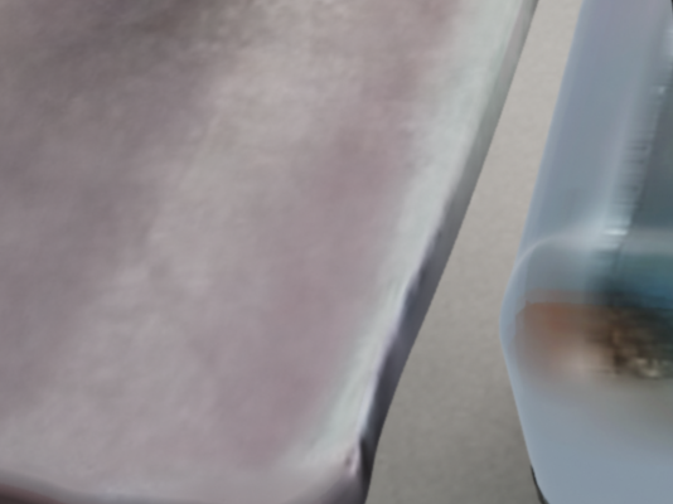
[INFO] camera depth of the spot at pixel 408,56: 1.28m.
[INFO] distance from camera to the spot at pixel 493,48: 1.27m.
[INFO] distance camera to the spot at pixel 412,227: 1.20m.
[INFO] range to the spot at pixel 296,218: 1.22m.
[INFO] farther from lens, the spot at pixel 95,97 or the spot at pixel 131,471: The spot at pixel 95,97.
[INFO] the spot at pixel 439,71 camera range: 1.27m.
